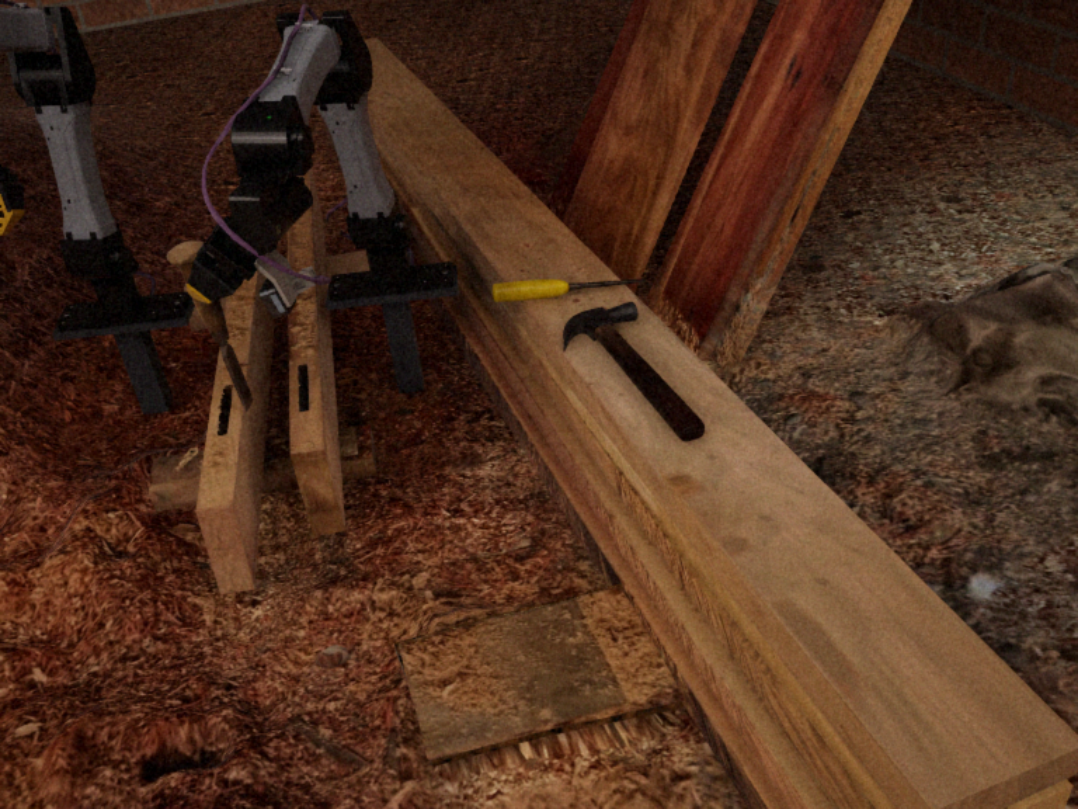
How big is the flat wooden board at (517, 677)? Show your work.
Physical size ≈ 28.8 cm
Endpoints: (414, 703), (655, 644)
Apparent size = √((655 − 414)² + (703 − 644)²) = 248 px
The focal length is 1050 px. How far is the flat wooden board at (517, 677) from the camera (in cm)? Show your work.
Distance from the camera = focal length × physical size / apparent size = 1050 × 28.8 / 248 = 121.9 cm
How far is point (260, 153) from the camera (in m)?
1.190
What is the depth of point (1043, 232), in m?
2.051
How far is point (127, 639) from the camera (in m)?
1.368
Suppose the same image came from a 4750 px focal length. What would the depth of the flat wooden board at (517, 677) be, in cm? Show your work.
Distance from the camera = focal length × physical size / apparent size = 4750 × 28.8 / 248 = 551.6 cm
